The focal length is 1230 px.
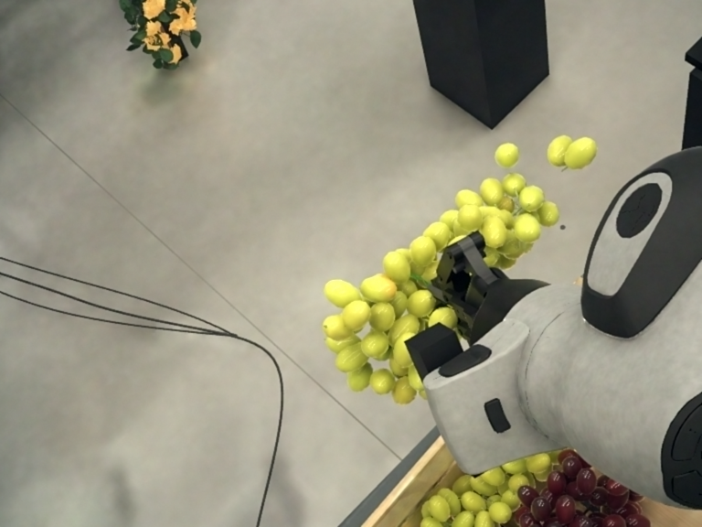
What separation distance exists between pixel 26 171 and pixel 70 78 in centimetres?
19.9

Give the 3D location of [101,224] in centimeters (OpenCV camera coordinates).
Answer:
(-41.8, -6.5, 206.2)

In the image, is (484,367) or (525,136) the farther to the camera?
(525,136)

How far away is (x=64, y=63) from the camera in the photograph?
2237 mm

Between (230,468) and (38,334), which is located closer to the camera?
(230,468)

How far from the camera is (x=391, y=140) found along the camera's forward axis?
2.036m

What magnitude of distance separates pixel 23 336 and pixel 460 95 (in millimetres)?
806

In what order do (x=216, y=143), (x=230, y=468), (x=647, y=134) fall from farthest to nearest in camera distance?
1. (x=216, y=143)
2. (x=647, y=134)
3. (x=230, y=468)

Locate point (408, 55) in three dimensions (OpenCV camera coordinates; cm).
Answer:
(9.8, -35.5, 210.9)

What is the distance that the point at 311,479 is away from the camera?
5.880ft

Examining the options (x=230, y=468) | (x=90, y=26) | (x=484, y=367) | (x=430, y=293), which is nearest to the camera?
(x=484, y=367)

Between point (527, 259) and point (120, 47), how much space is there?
85.8 centimetres

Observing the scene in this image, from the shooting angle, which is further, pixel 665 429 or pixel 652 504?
pixel 652 504

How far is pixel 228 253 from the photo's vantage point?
1.992m

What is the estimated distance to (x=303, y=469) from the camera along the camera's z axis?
1.801m

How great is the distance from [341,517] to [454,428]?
3.574 ft

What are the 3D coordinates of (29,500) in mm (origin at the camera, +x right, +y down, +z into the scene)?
(-483, 357, 1856)

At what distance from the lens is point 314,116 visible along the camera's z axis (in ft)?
6.842

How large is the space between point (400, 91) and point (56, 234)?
0.627 metres

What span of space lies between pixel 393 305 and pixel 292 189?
3.767 feet

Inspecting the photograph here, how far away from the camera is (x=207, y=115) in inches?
83.72

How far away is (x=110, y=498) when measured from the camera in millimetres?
1835

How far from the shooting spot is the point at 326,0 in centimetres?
219.6
